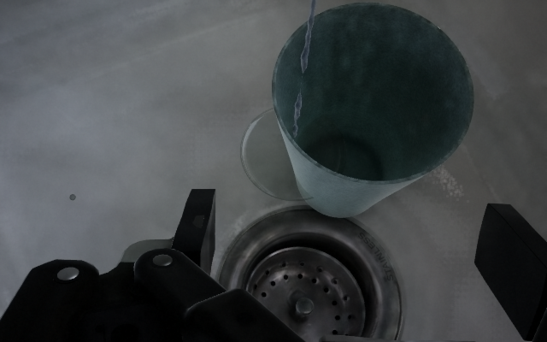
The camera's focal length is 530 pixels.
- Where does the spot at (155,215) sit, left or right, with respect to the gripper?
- left
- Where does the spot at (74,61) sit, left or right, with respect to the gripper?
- left
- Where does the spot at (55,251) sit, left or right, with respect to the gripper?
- left
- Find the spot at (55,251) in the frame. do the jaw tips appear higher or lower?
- higher
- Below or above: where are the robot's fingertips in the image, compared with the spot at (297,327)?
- above
